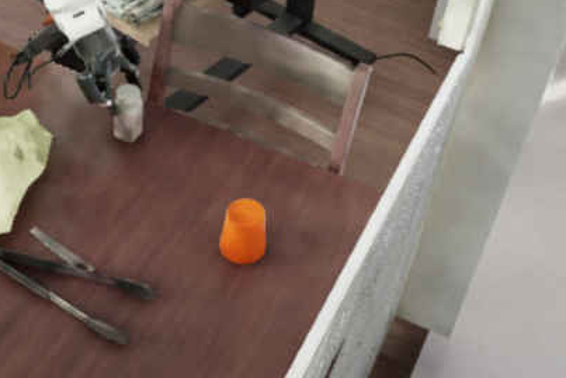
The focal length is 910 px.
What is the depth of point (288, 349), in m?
1.385
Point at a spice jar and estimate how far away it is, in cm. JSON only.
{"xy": [129, 129], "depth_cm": 165.0}
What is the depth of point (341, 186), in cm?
166.1
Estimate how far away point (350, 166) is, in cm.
280.3
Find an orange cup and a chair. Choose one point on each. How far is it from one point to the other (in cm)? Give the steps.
Orange cup: at (249, 242), depth: about 147.0 cm
Chair: at (291, 66), depth: about 170.7 cm
Gap in the image plane: about 30.1 cm
Depth gap = 170.7 - 147.0 = 23.7 cm
Straight-line distance = sqrt(gap in the image plane^2 + depth gap^2) = sqrt(30.1^2 + 23.7^2) = 38.3 cm
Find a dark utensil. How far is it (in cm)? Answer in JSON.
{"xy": [106, 328], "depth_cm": 134.0}
